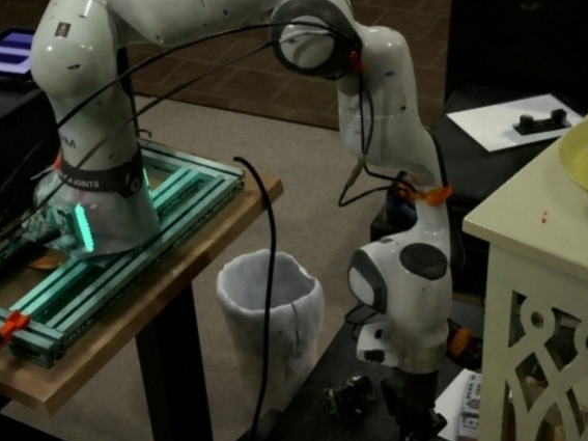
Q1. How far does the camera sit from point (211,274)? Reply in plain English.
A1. Relative to the camera, point (211,274) sits at a depth of 2.90 metres.

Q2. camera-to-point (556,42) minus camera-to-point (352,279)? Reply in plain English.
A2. Subtracting the depth of point (352,279) from that of point (556,42) gives 1.05 metres.

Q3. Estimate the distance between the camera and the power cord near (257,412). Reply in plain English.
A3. Measured from the camera, the power cord near (257,412) is 2.00 metres away.

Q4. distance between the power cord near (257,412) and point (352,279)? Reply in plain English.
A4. From the power cord near (257,412) to point (352,279) it is 0.45 metres.

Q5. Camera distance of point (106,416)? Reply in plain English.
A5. The distance between the lens and point (106,416) is 2.48 metres.

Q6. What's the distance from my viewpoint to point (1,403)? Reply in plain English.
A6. The distance between the lens and point (1,403) is 1.59 metres.

